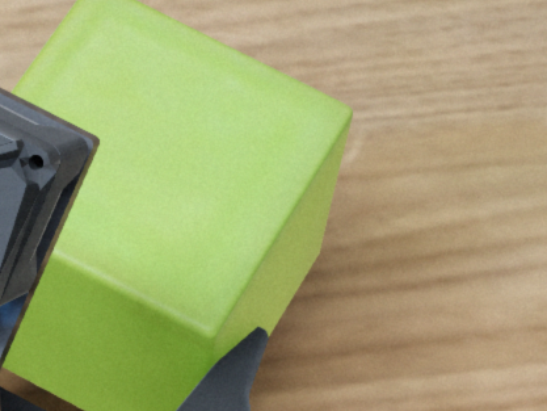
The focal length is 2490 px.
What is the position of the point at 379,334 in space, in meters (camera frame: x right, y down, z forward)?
(0.023, 0.028, 0.541)

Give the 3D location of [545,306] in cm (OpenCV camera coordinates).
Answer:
(6.0, 2.2, 55.0)

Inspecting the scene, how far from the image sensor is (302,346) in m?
0.54

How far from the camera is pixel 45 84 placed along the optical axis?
447 mm

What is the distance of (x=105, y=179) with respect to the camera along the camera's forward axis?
0.44 meters

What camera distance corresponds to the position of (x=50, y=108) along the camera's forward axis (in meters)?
0.45

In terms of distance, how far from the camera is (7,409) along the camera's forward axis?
0.39 metres

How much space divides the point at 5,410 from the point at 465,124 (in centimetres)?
20.5

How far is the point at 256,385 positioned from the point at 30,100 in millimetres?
110

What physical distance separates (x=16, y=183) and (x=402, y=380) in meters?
0.22

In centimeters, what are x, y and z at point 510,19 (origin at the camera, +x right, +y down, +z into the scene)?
(5.6, -4.4, 59.1)

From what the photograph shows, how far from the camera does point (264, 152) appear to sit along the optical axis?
0.45m

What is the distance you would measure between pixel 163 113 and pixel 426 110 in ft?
0.45

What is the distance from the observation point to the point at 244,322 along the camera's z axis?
0.45 meters

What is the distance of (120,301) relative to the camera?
43.1cm

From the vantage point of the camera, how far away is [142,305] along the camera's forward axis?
16.87 inches
